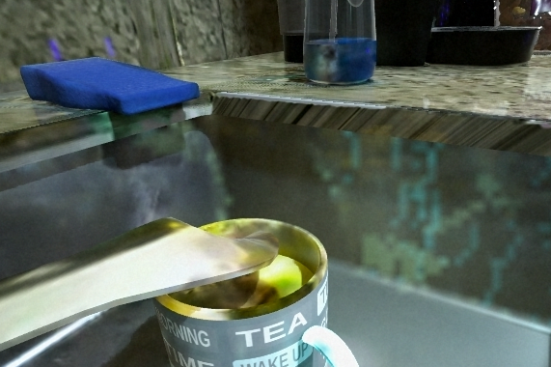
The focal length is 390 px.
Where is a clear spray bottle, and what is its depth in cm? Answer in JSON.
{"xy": [330, 36], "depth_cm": 30.3}
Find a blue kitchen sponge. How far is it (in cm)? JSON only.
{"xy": [150, 90], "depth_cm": 25.3}
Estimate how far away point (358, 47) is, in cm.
30.8
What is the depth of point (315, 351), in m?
0.192
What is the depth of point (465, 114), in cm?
22.8
